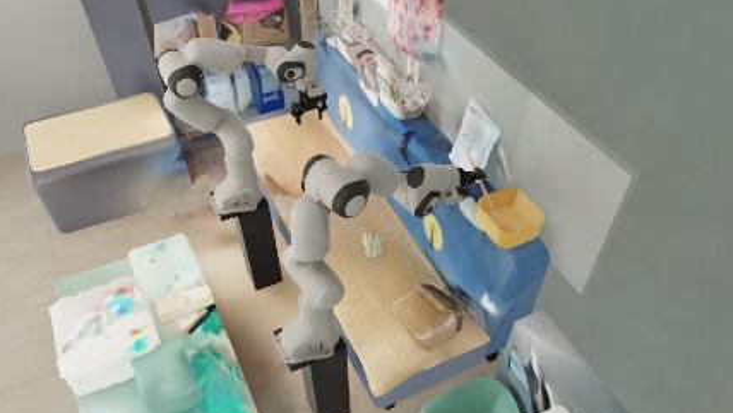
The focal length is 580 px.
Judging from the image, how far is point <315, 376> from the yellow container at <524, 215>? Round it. 0.9 metres
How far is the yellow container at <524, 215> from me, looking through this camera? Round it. 2.1 metres
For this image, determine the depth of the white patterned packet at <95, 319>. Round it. 2.0 metres
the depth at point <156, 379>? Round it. 1.9 metres
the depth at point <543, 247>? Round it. 2.0 metres
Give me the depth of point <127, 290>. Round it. 2.1 metres
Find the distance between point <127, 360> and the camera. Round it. 2.0 metres
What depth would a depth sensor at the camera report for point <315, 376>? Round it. 2.0 metres
